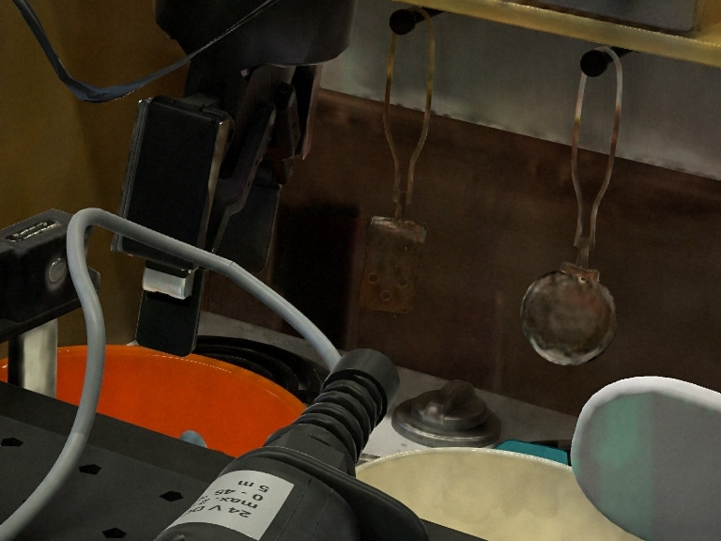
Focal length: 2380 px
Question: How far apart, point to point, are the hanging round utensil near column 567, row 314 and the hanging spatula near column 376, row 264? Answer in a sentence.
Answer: The distance of the hanging round utensil near column 567, row 314 from the hanging spatula near column 376, row 264 is about 98 millimetres.

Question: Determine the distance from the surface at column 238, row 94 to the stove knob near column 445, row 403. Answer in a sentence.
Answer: The 3D distance between the surface at column 238, row 94 and the stove knob near column 445, row 403 comes to 327 millimetres.

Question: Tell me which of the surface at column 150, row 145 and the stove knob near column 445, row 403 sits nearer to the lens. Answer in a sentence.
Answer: The nearer to the camera, of the surface at column 150, row 145 and the stove knob near column 445, row 403, is the surface at column 150, row 145.

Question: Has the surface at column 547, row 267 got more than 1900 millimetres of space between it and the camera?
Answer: no

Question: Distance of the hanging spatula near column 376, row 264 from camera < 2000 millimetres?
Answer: yes

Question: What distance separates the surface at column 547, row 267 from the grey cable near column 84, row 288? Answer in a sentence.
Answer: A straight line from the surface at column 547, row 267 to the grey cable near column 84, row 288 would be 588 millimetres long.

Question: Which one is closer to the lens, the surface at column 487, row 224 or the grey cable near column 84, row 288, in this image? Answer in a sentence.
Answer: Of the surface at column 487, row 224 and the grey cable near column 84, row 288, the lower depth value goes to the grey cable near column 84, row 288.

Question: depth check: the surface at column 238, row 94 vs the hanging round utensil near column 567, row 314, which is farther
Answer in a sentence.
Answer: In this photo, of the surface at column 238, row 94 and the hanging round utensil near column 567, row 314, the more distant one is the hanging round utensil near column 567, row 314.

